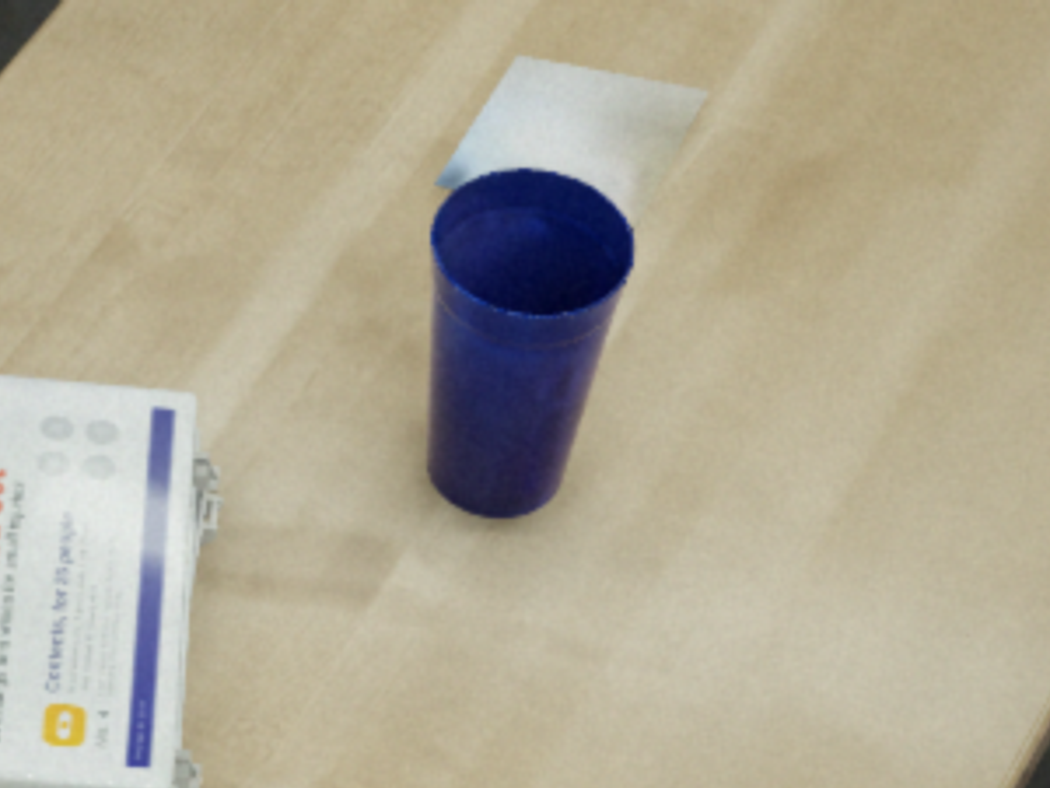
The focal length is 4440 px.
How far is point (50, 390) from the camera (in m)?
1.977
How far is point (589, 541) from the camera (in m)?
2.019
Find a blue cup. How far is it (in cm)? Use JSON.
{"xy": [519, 369], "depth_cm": 193.0}
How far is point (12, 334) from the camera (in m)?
2.085
